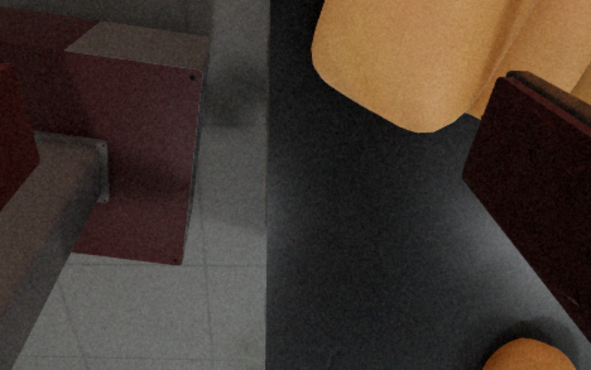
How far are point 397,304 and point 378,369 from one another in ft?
0.239

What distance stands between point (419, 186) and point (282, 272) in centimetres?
9.8

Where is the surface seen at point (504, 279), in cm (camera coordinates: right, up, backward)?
(12.7, -5.8, -28.9)

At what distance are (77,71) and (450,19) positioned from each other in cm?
84.5

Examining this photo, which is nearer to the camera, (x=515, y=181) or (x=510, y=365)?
(x=515, y=181)

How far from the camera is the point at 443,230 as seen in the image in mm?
260

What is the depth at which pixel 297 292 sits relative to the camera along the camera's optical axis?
0.281m

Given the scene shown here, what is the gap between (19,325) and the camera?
1.940 ft

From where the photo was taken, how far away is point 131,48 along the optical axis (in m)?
0.847

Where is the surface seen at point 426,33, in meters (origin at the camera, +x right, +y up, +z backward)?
(0.042, 0.051, -0.143)

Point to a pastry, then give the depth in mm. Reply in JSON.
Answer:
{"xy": [419, 28], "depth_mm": 143}

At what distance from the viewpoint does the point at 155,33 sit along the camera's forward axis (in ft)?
3.174

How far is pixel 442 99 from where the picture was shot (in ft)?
0.512

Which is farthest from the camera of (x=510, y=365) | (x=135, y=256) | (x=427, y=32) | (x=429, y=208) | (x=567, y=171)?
(x=135, y=256)

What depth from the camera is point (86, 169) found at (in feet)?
2.703

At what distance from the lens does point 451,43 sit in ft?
0.475

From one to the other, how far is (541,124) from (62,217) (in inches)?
31.43

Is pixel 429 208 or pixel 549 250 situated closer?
pixel 549 250
